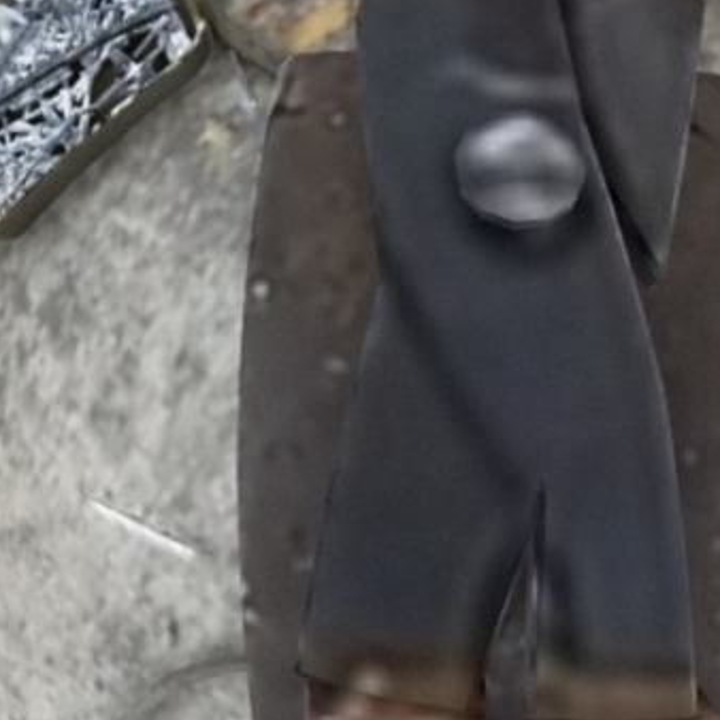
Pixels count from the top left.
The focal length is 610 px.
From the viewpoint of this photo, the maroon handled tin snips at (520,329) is 4.6 centimeters away.
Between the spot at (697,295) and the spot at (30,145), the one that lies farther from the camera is the spot at (30,145).
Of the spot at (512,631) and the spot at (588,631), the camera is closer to the spot at (588,631).
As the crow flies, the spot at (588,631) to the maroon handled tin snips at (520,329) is 2.5 centimeters.
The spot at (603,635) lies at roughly 4.2 centimeters from the camera.
